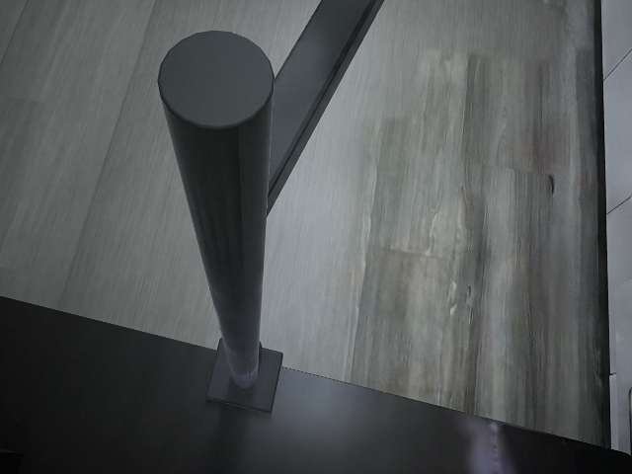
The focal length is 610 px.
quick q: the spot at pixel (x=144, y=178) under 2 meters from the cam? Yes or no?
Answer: Yes
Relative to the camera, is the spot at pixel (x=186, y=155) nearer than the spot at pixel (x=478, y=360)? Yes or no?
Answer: Yes
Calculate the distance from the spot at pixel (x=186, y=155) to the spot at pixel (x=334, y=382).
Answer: 0.57 meters
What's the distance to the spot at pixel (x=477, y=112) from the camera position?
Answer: 1.75 meters
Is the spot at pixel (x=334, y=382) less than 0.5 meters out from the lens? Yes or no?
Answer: No
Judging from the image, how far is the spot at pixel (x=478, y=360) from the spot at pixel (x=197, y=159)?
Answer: 1.43 meters
